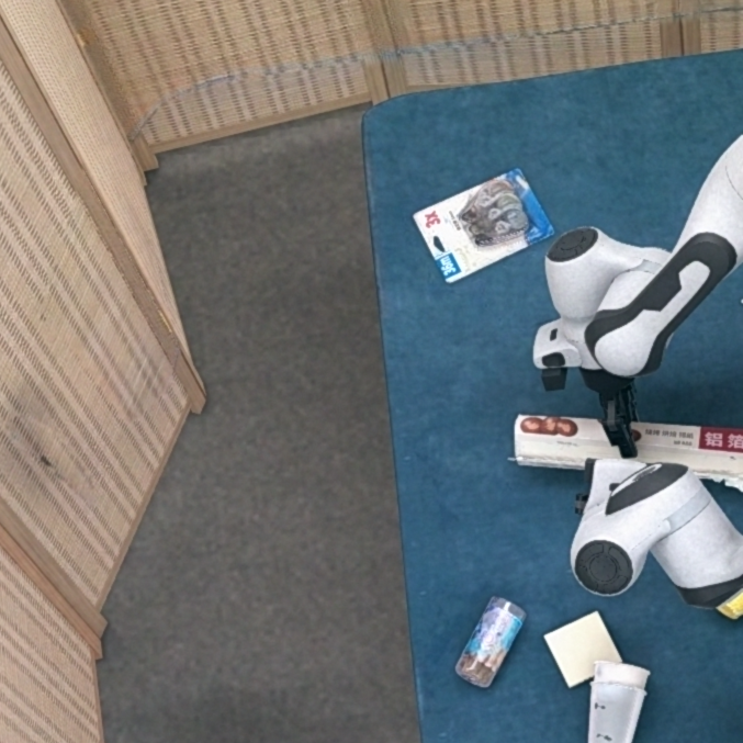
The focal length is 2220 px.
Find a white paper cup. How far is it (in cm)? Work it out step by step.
Location: (609, 712)
Edges: (590, 713), (636, 722)
Apparent size = sqrt((636 - 590)^2 + (722 - 713)^2) = 47 px
Real size ≈ 6.0 cm
Depth = focal length * real size / apparent size = 2220 * 6.0 / 47 = 283.4 cm
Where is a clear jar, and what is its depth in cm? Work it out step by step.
Location: (484, 650)
Edges: (469, 681), (506, 611)
Apparent size = sqrt((506 - 469)^2 + (681 - 611)^2) = 79 px
Real size ≈ 10.6 cm
Depth = focal length * real size / apparent size = 2220 * 10.6 / 79 = 297.9 cm
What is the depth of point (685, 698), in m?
2.907
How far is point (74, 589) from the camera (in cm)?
369.0
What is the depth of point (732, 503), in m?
3.001
